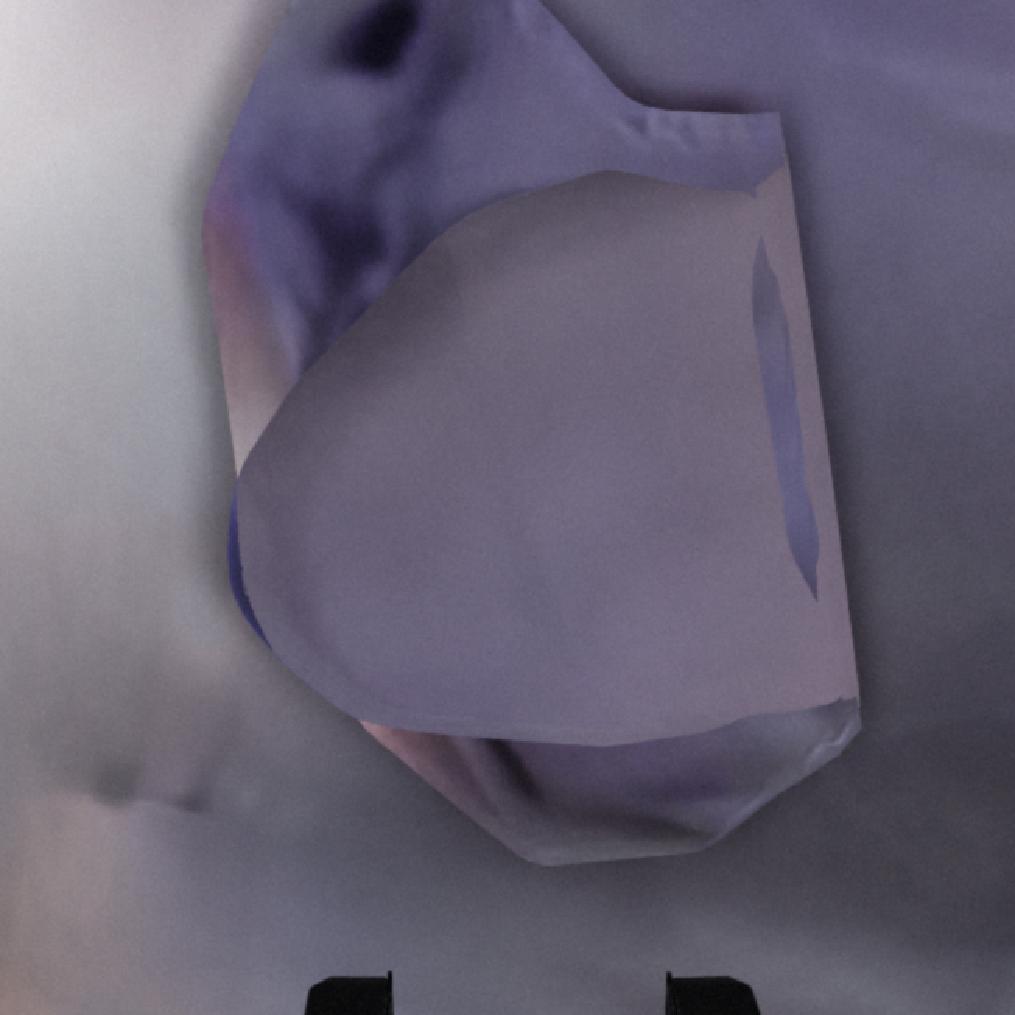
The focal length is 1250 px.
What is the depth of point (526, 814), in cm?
24.1
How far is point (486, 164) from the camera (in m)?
0.163
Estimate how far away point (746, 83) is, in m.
0.163
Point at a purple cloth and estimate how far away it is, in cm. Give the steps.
Position in the image: (637, 570)
Opposite edges: (232, 439), (817, 365)
Size in the image = √((817 − 232)² + (439 − 365)²) = 590 px
True size ≈ 8.7 cm
Depth = focal length × true size ÷ size in the image = 1250 × 8.7 ÷ 590 = 18.4 cm
